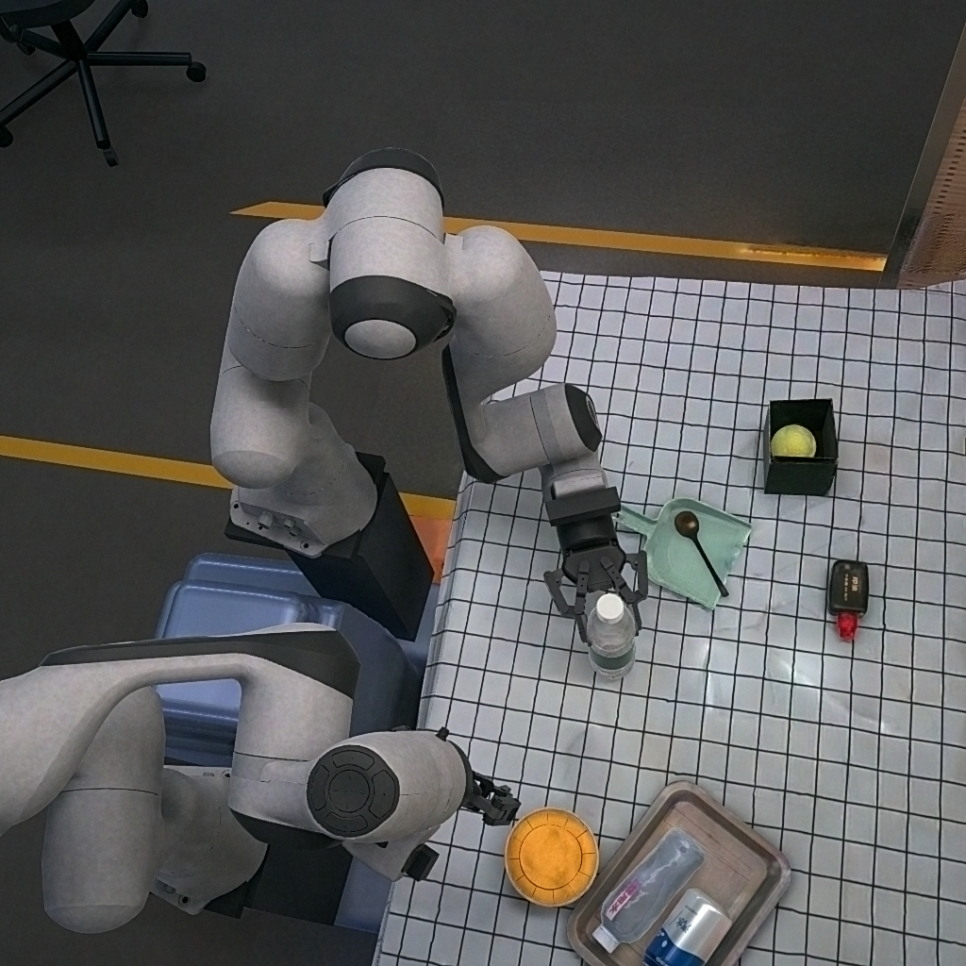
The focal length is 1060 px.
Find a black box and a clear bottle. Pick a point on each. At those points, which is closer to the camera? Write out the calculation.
Black box: at (809, 482), depth ≈ 148.8 cm
Clear bottle: at (618, 641), depth ≈ 129.8 cm
Depths: 129.8 < 148.8
Closer: clear bottle
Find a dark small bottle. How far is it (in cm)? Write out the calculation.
Position in the image: (843, 594)
Edge pixels: (846, 612), (851, 561)
Apparent span = √((851 − 846)² + (612 − 561)²) = 51 px
Physical span ≈ 7.2 cm
Depth = focal length × physical span ÷ apparent span = 1060 × 7.2 ÷ 51 = 149.6 cm
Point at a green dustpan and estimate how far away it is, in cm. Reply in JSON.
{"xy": [722, 529], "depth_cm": 151.5}
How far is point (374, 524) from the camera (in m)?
1.59
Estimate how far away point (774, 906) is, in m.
1.29
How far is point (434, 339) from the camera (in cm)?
102.5
